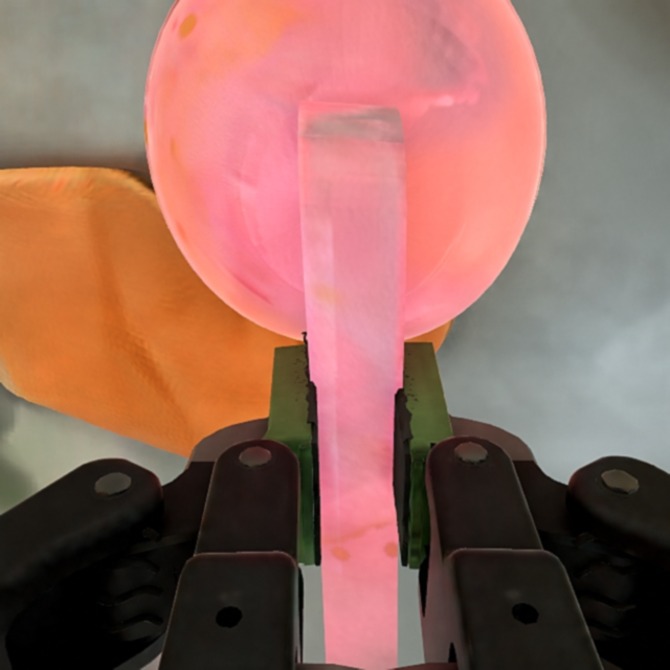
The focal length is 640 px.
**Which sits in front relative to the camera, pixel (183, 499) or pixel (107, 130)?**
pixel (183, 499)

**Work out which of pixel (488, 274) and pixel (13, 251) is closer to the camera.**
pixel (488, 274)

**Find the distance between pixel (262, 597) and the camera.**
6.2 centimetres

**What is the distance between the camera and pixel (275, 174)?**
11.7 centimetres

